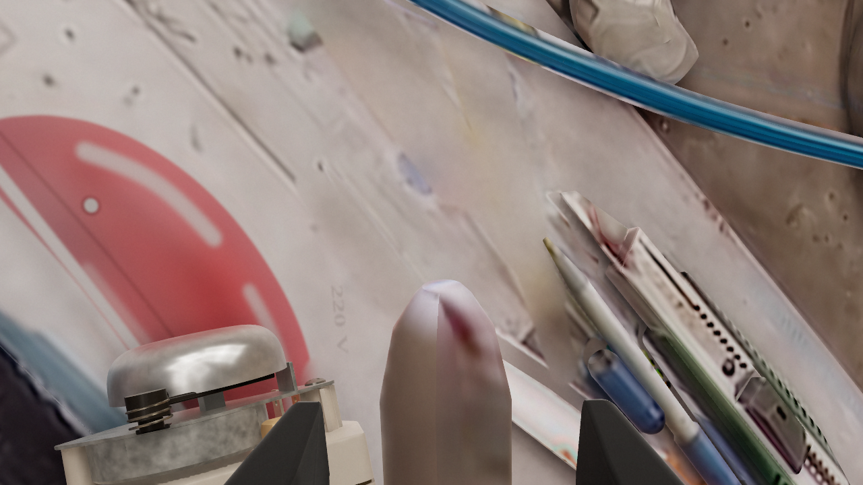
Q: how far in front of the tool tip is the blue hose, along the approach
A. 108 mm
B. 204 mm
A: B
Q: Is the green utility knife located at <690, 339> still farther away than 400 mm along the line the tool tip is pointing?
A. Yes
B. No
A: B
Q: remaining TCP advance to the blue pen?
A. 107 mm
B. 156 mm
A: B
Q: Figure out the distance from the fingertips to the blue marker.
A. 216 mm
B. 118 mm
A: A
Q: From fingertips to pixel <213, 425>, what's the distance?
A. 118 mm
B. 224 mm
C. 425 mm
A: A
